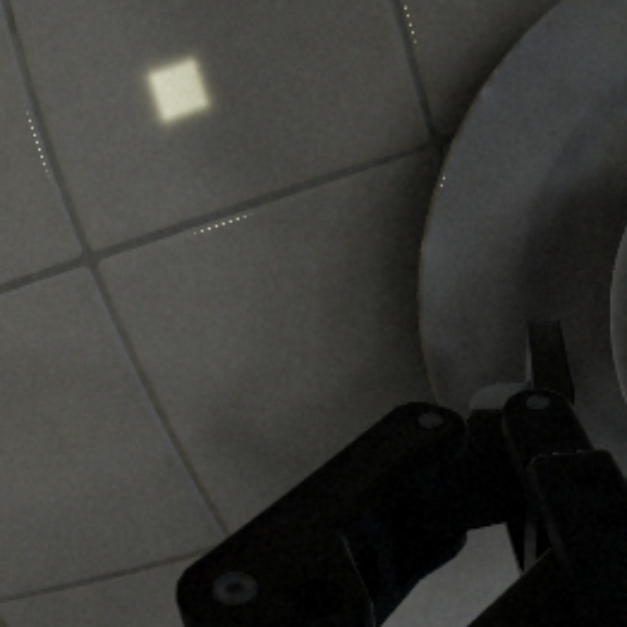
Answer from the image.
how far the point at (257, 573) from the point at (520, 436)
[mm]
Around 48 mm.
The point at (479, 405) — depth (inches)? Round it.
Around 5 in.
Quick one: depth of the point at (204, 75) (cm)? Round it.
Around 20 cm.
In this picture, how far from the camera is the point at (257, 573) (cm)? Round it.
Around 8 cm.
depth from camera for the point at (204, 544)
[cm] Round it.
Around 25 cm.
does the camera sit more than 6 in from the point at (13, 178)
Yes.
